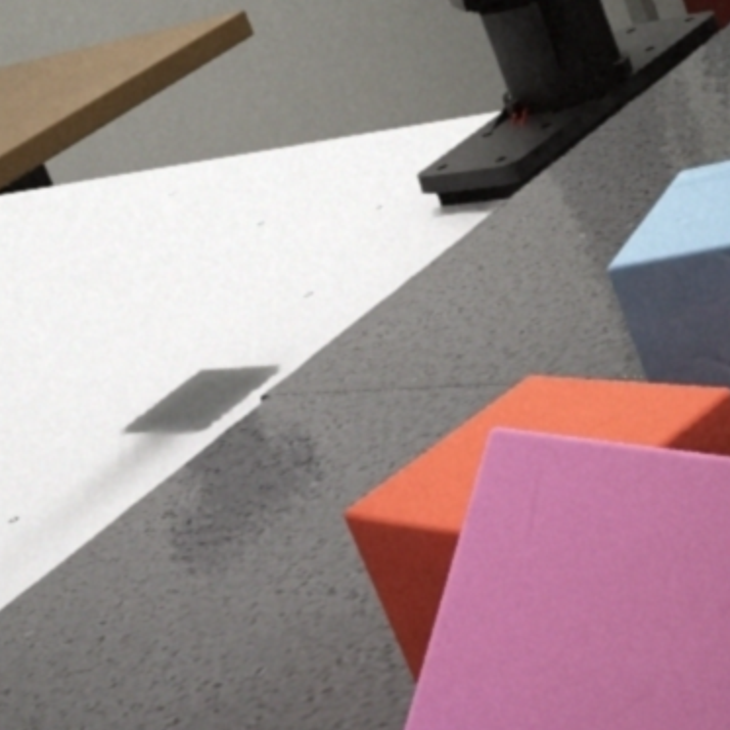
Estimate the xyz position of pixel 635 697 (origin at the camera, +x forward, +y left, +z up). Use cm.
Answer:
(29.1, -3.8, -4.6)

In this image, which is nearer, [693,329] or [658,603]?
[658,603]

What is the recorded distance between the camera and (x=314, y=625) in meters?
0.484

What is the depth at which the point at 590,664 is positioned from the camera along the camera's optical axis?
0.971 ft

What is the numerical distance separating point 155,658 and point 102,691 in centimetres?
1.5

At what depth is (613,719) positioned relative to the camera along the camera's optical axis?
0.291 m

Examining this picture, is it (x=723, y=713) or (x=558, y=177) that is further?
(x=558, y=177)

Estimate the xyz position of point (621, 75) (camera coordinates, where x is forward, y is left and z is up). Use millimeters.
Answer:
(1092, -133, 151)

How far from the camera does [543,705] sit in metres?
0.296

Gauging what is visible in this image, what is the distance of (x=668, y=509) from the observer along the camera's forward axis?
0.301 metres

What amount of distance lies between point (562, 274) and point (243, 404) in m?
0.307

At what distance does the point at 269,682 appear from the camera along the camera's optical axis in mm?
466

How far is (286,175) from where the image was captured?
127.3cm

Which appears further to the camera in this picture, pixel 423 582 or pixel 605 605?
pixel 423 582

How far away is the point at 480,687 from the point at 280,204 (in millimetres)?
925

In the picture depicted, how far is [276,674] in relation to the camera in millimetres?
469

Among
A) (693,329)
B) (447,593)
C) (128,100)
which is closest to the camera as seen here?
(447,593)

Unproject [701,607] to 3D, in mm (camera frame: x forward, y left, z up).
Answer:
(293, -47, -34)

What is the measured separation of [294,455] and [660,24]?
2.125 ft

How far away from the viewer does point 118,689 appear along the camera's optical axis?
1.614 ft

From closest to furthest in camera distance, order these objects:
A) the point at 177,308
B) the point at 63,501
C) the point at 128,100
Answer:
the point at 63,501
the point at 177,308
the point at 128,100

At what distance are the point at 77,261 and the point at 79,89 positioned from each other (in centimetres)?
87.8

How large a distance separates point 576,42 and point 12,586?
1.418 ft
